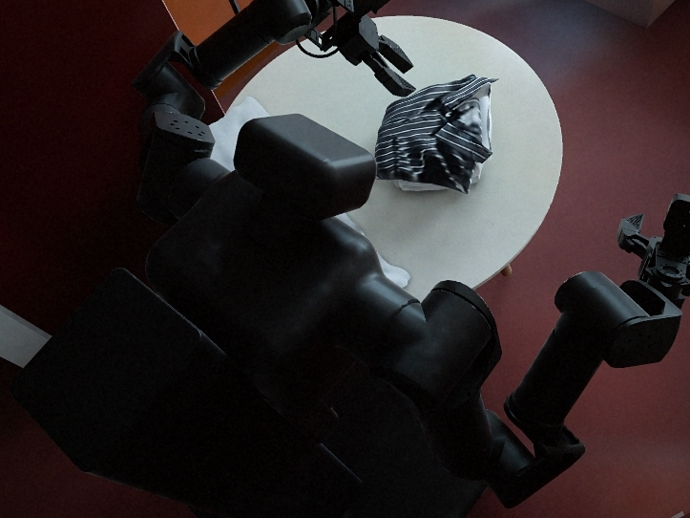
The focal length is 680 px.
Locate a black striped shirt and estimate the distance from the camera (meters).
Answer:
[420,140], 1.395 meters

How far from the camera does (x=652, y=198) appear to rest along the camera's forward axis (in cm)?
211.7

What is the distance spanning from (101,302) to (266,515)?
0.576 metres

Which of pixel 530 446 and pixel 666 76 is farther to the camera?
pixel 666 76

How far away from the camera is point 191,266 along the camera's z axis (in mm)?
817

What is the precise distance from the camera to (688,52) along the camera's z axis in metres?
2.321

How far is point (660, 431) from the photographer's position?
182.7 centimetres

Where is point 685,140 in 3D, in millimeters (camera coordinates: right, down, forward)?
(1048, -364, 2180)

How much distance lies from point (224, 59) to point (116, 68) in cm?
49.8

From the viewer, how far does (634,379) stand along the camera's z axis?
1895mm

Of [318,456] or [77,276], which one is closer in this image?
[318,456]

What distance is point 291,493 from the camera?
1.184m

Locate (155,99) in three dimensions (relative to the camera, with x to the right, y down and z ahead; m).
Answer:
(-0.336, -0.281, 1.178)

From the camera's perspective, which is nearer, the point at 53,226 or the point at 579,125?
the point at 53,226

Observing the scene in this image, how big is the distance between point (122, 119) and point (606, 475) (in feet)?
5.011

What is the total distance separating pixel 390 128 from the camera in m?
1.437

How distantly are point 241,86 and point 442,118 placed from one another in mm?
1432

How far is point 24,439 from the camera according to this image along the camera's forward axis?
2.152 meters
